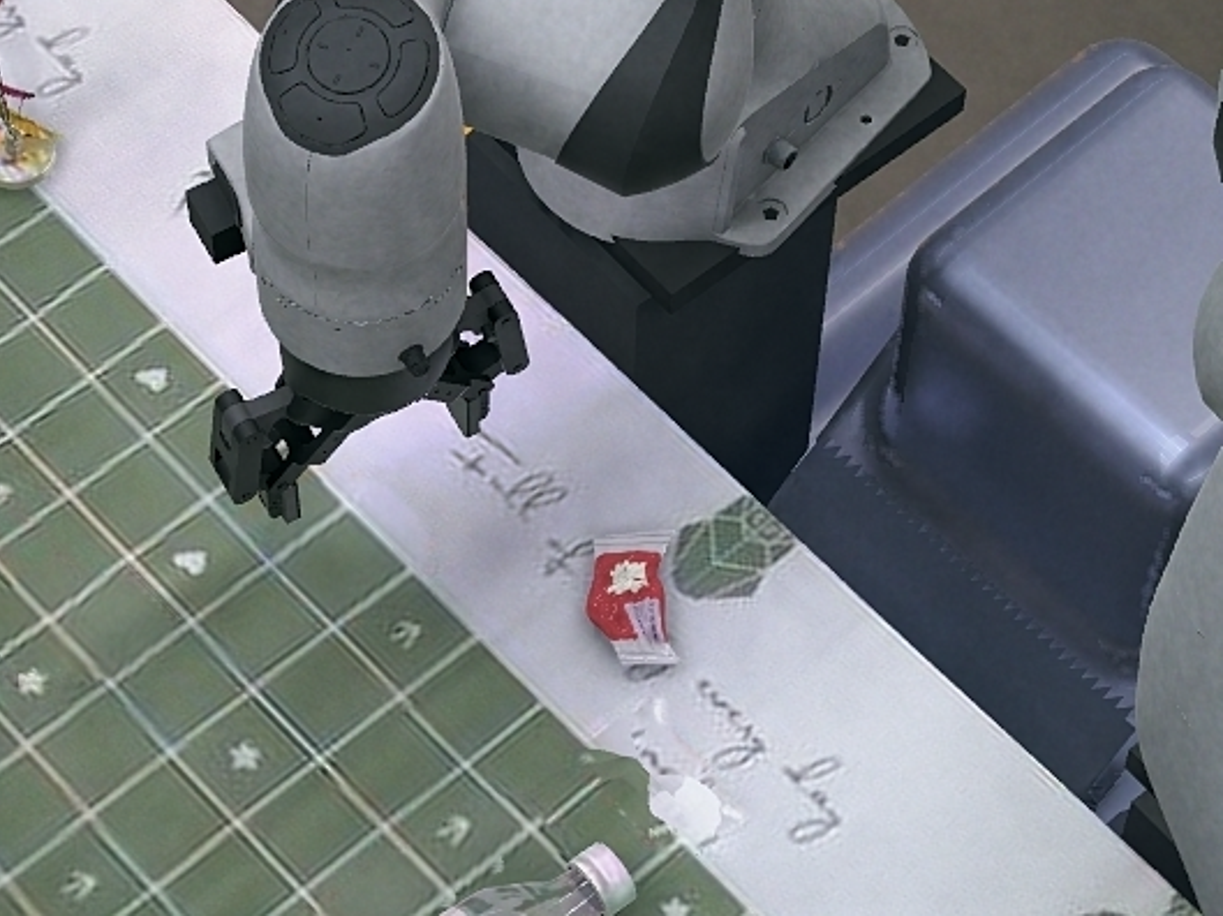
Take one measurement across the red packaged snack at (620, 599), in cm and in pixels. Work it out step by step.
True size ≈ 3.8 cm
Opposite edges: (587, 601), (665, 597)
Size in pixels = √((665 - 587)² + (601 - 597)²) = 78 px
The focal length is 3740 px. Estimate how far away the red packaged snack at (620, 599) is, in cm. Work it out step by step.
Distance from the camera = focal length × true size / size in pixels = 3740 × 3.8 / 78 = 182.2 cm
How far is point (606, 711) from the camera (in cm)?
178.3
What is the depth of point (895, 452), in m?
2.019
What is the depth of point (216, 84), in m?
1.986
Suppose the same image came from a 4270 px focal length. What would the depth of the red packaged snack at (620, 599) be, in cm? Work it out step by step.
Distance from the camera = focal length × true size / size in pixels = 4270 × 3.8 / 78 = 208.0 cm
